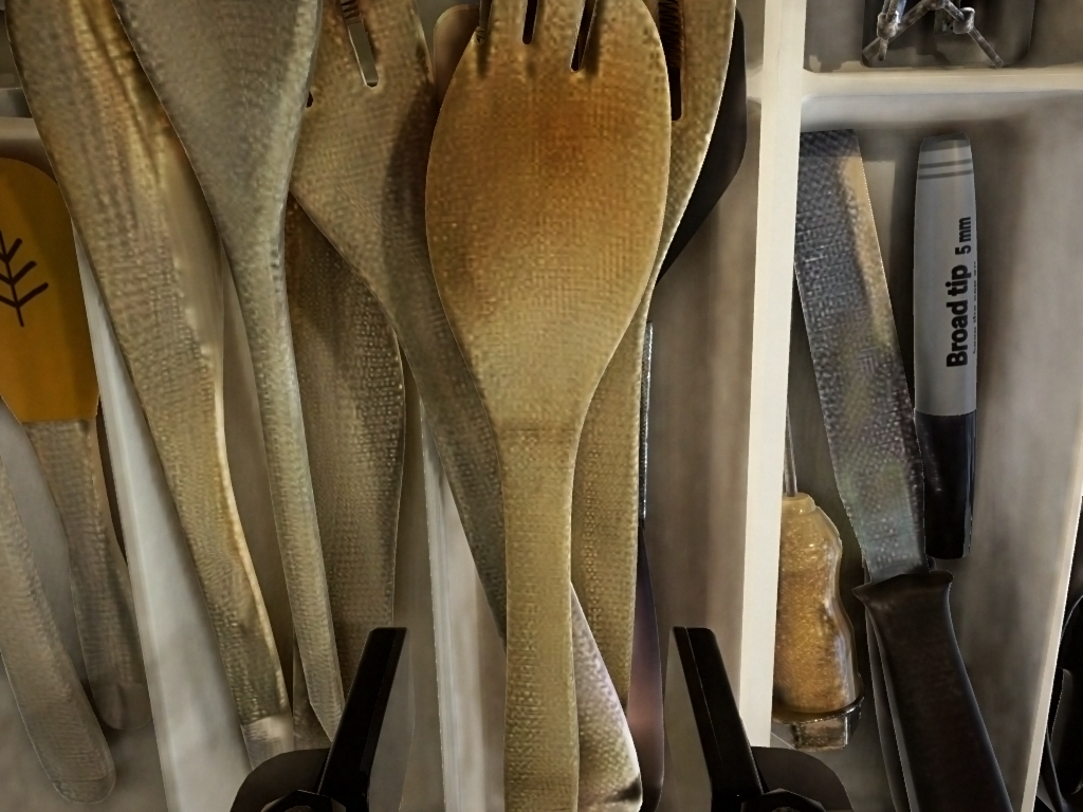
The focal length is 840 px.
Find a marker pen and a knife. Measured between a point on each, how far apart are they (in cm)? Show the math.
Marker pen: at (951, 503), depth ≈ 27.8 cm
Knife: at (918, 679), depth ≈ 26.7 cm
Gap across the image ≈ 5.7 cm
Depth gap = 27.8 − 26.7 = 1.1 cm
Distance = √(gap across the image² + depth gap²) = √(5.7² + 1.1²) = 5.8 cm
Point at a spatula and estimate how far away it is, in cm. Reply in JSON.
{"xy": [37, 661], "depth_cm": 28.4}
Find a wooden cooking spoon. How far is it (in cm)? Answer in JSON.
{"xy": [223, 72], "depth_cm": 20.4}
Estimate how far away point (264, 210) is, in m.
0.215
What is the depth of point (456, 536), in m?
0.266
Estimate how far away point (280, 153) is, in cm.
20.8
